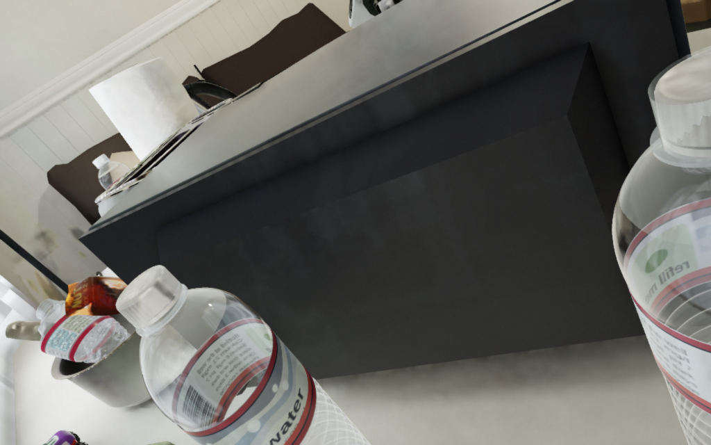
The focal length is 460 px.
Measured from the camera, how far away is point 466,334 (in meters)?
0.250

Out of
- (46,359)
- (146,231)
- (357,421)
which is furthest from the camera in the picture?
(46,359)

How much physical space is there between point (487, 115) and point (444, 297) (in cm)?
9.7

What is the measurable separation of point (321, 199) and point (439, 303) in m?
0.082

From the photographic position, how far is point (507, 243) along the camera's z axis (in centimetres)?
20.5

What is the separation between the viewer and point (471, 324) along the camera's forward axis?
0.244 m

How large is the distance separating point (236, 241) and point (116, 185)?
0.434 metres

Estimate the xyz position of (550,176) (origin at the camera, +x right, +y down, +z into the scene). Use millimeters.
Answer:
(76, -18, 180)

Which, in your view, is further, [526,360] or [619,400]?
[526,360]

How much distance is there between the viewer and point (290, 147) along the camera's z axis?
0.229m

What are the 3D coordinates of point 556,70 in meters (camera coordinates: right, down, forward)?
(0.075, -0.056, 0.172)

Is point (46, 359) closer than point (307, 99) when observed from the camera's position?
No

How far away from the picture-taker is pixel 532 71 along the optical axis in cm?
17.7

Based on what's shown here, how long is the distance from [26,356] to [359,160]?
900 millimetres

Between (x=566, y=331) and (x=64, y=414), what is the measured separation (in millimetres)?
614

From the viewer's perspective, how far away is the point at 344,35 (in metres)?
0.383

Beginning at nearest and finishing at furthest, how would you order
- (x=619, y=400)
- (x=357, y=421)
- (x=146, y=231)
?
(x=619, y=400)
(x=146, y=231)
(x=357, y=421)

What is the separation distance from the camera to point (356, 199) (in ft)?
0.691

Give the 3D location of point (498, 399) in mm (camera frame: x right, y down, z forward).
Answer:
(89, 110, 288)

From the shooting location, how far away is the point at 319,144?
0.224 meters

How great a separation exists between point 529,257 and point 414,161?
0.068 meters

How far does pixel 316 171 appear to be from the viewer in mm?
227

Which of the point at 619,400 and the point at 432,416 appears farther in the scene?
the point at 432,416
